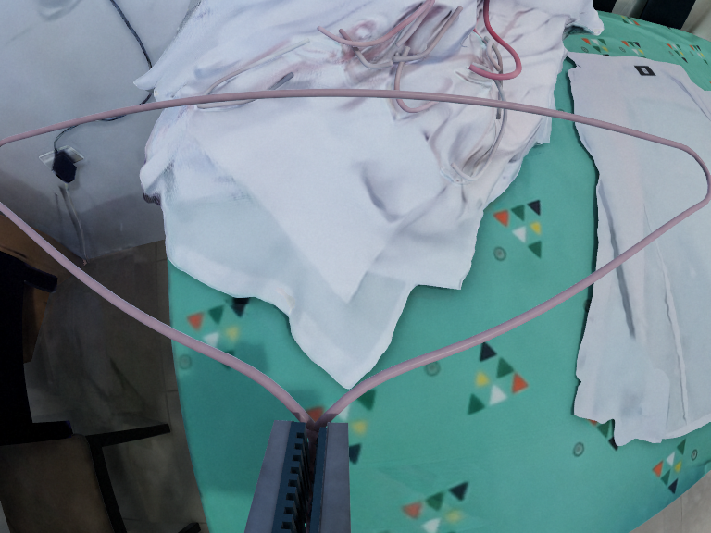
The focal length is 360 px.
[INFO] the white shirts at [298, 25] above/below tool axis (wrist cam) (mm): 179 up
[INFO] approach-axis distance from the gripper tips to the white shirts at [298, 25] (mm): 254
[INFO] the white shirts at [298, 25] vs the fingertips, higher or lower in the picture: higher
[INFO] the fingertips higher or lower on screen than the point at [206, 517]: higher
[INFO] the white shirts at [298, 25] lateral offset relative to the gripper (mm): 37 to the left
